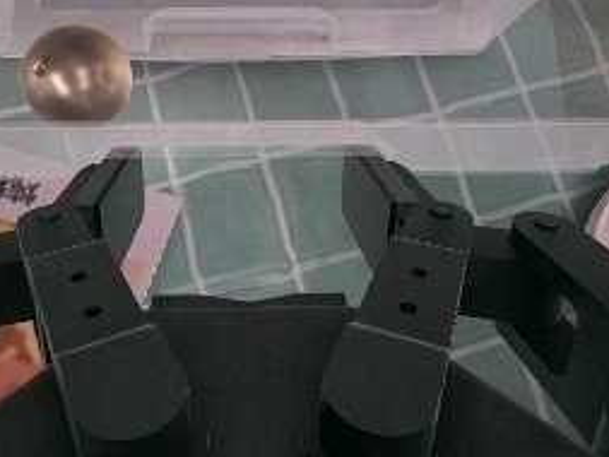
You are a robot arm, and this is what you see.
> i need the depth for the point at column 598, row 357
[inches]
4
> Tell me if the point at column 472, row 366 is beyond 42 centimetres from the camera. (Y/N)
N
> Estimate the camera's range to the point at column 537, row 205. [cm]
24
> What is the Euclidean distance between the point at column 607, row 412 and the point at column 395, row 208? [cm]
5
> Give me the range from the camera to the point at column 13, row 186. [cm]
22
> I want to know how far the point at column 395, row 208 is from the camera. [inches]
5
